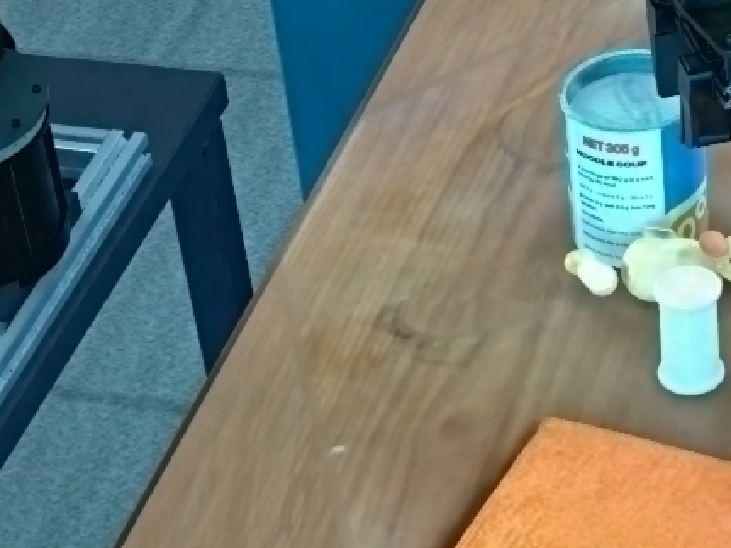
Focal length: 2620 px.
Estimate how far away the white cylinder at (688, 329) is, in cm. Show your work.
True size ≈ 5.6 cm
Endpoints: (686, 266), (691, 395)
Size in the image = √((691 − 686)² + (395 − 266)²) = 129 px
Depth = focal length × true size / size in the image = 2620 × 5.6 / 129 = 113.7 cm
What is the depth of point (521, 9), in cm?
139.0
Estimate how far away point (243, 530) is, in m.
1.105
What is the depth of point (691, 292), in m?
1.119
